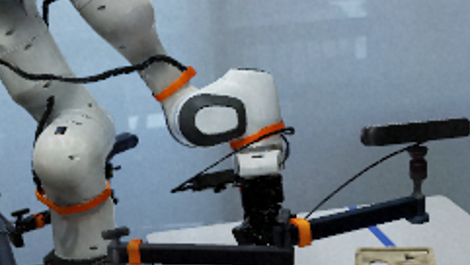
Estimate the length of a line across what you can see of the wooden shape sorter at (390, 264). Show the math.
Actual size: about 11.6 cm
Edges: (361, 264), (428, 264)
Size in the image = 428 - 361 = 67 px
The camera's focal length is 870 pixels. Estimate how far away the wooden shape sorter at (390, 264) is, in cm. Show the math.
Depth = focal length * actual size / size in the image = 870 * 11.6 / 67 = 150.6 cm
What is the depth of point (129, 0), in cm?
137.2
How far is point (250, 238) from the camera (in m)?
1.458
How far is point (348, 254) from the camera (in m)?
1.899
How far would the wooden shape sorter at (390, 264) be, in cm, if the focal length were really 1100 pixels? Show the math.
Depth = focal length * actual size / size in the image = 1100 * 11.6 / 67 = 190.4 cm
